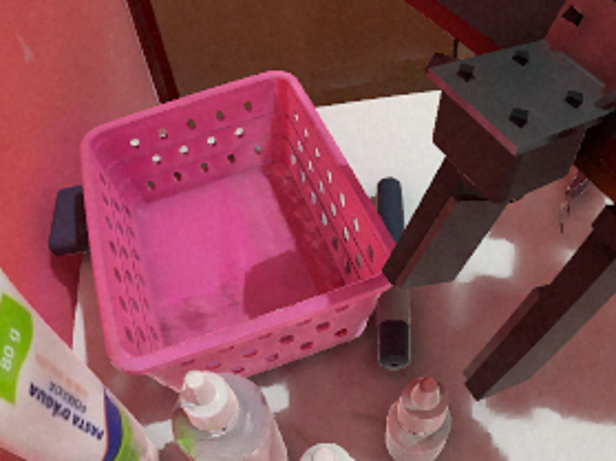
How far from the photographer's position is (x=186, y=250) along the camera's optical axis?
0.317 m

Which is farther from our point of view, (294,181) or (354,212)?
(294,181)

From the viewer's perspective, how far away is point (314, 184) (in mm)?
310

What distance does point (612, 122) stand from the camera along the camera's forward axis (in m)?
0.113

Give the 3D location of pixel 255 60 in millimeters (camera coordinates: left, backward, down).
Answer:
(64, -690, -208)

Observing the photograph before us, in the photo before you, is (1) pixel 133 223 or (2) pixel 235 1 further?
(2) pixel 235 1

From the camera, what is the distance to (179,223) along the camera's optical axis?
1.082 feet

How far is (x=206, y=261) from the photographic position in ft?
1.022

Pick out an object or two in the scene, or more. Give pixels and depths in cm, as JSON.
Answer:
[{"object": "translucent dropper bottle", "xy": [246, 453], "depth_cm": 18.7}, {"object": "pink plastic basket", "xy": [173, 294], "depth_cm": 30.0}, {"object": "white ointment tube", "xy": [34, 420], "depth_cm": 15.9}]

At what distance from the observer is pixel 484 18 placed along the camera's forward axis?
138mm

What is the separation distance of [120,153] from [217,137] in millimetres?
56

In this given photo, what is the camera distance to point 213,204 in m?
0.337

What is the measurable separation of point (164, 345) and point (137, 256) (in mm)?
54

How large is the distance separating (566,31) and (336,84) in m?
0.635

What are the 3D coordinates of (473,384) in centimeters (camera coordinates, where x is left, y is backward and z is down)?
(-4.7, -15.6, 4.4)

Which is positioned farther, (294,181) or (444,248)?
(294,181)

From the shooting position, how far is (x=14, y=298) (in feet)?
0.550
